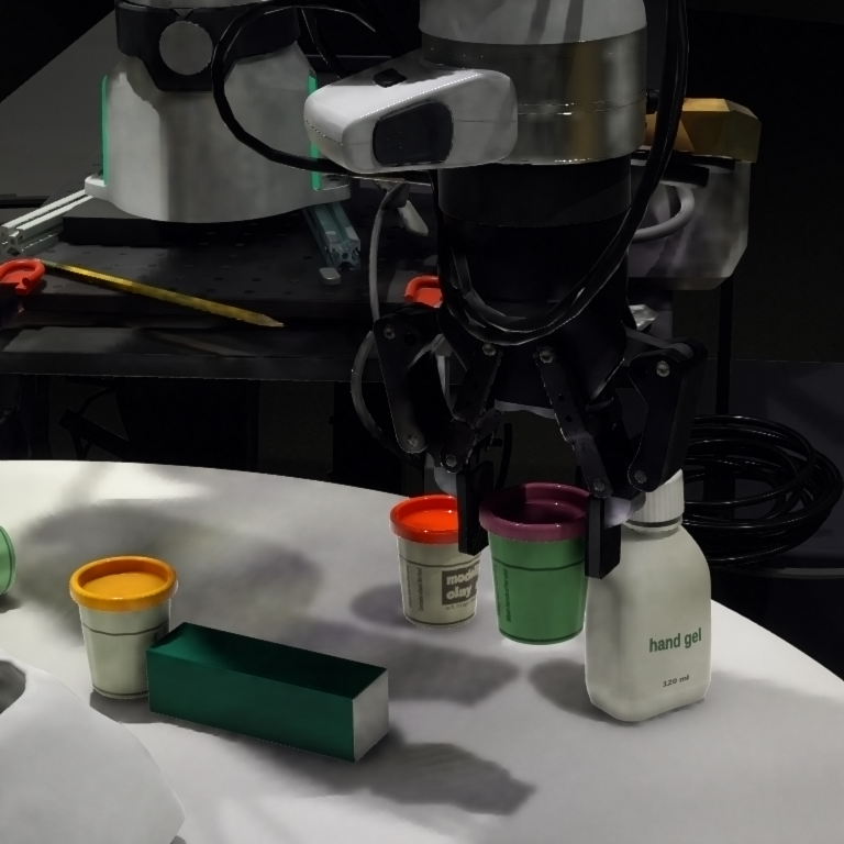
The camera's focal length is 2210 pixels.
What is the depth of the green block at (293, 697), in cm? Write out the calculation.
Real size ≈ 11.8 cm
Edge pixels: (146, 663), (388, 719)
Size in the image = √((388 − 146)² + (719 − 663)²) = 248 px
Distance = focal length × real size ÷ size in the image = 2210 × 11.8 ÷ 248 = 105.2 cm
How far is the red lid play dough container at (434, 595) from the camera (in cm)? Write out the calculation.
Real size ≈ 4.0 cm
Edge pixels: (400, 580), (477, 587)
Size in the image = √((477 − 400)² + (587 − 580)²) = 77 px
Distance = focal length × real size ÷ size in the image = 2210 × 4.0 ÷ 77 = 114.8 cm
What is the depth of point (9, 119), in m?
1.92
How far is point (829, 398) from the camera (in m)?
2.05
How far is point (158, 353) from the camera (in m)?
1.35
